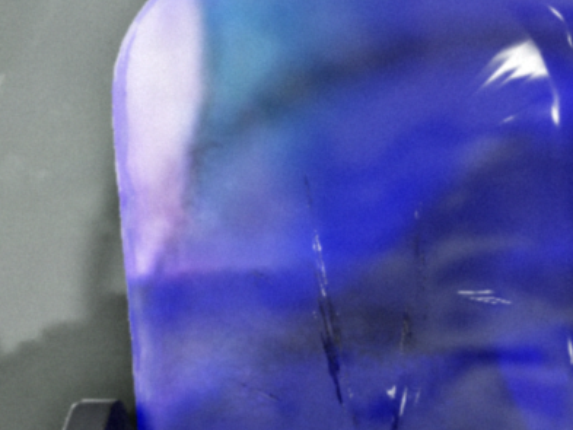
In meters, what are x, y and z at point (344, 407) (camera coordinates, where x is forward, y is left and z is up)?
(0.103, -0.008, -0.027)

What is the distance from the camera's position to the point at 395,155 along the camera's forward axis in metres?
0.101

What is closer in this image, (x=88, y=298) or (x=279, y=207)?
(x=279, y=207)

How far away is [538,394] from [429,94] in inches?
1.72

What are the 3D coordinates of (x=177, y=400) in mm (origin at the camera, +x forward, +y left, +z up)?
(109, 15, -26)

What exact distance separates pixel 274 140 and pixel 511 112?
3.2 cm

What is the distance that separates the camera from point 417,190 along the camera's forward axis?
10.1cm

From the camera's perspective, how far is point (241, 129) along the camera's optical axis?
0.340ft

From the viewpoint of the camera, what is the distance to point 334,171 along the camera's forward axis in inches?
4.00

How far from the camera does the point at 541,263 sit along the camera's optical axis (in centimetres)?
10.0

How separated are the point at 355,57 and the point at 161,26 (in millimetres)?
26

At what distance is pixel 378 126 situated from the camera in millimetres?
101

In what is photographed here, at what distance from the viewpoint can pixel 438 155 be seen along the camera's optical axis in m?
0.100

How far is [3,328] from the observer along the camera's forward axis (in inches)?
5.67

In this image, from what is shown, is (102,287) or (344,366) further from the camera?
(102,287)

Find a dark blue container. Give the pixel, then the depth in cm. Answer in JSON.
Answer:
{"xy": [442, 85], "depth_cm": 9.9}

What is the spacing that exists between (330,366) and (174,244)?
0.090 ft
